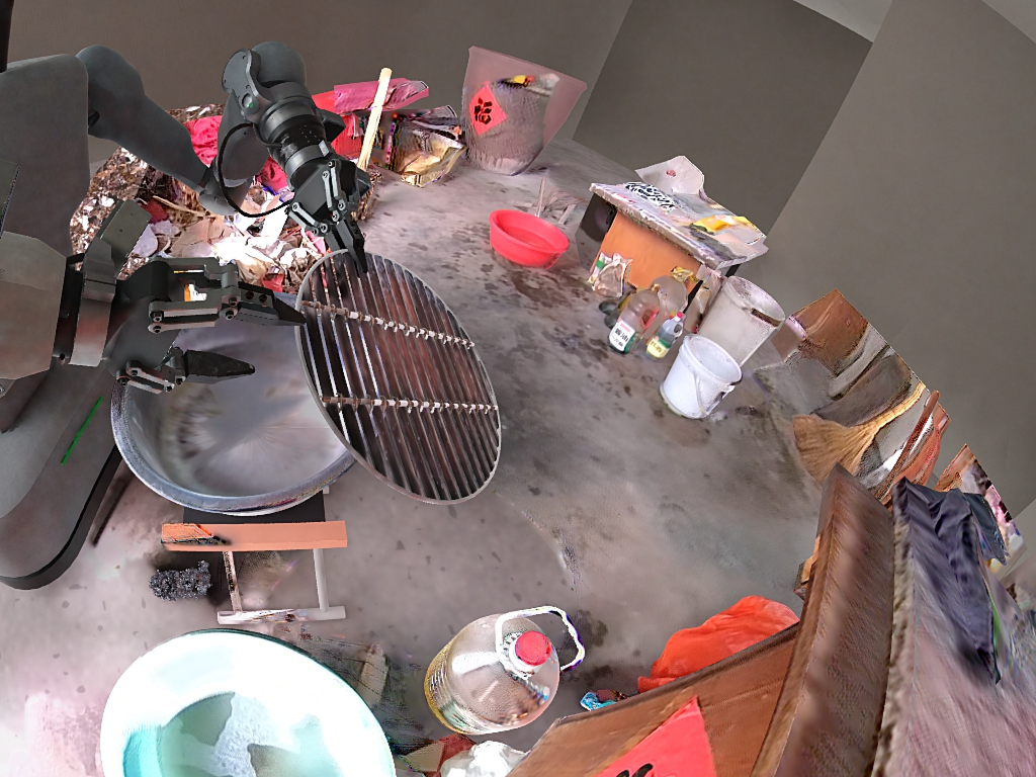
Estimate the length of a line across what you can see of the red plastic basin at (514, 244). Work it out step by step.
Actual size ~ 32.8 cm
Opposite edges: (489, 223), (558, 257)
Apparent size = sqrt((558 - 489)**2 + (257 - 223)**2) = 77 px
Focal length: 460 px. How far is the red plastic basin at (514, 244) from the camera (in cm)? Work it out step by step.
Distance = focal length * actual size / apparent size = 460 * 32.8 / 77 = 195.9 cm
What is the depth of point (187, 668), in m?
0.457
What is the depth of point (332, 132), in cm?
48.6
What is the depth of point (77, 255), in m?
0.193
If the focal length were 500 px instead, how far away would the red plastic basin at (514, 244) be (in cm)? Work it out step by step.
Distance = focal length * actual size / apparent size = 500 * 32.8 / 77 = 213.0 cm
